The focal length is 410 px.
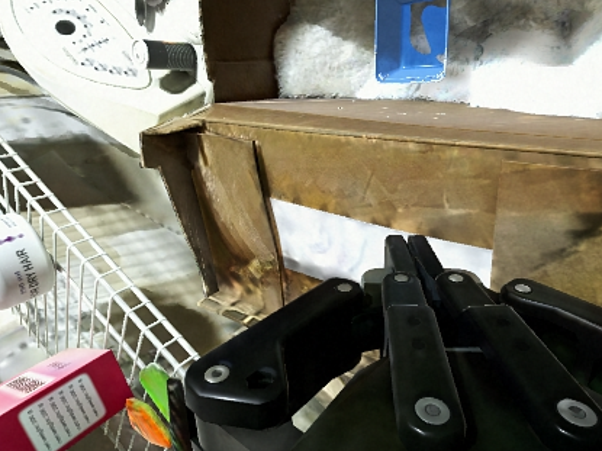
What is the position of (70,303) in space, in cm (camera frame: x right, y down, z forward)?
(-40.2, 13.8, 73.0)

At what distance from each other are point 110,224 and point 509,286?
2.950 feet

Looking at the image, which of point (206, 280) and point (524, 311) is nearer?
point (524, 311)

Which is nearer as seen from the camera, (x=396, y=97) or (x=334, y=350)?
(x=334, y=350)

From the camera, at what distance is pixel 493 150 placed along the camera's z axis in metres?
0.18

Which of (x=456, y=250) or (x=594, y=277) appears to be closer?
(x=594, y=277)

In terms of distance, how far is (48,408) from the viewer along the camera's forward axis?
16.07 inches

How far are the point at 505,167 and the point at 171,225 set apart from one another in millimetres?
863

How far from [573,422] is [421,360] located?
0.03m

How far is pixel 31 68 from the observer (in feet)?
2.21

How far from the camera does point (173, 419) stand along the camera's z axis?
325 millimetres

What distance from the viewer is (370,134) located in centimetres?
21.7

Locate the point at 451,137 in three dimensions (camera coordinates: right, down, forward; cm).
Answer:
(7.5, -4.4, 19.9)

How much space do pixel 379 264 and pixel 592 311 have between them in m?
0.15

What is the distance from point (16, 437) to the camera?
15.24 inches

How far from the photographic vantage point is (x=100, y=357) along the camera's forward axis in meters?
0.45

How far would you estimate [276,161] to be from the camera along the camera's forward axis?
265mm
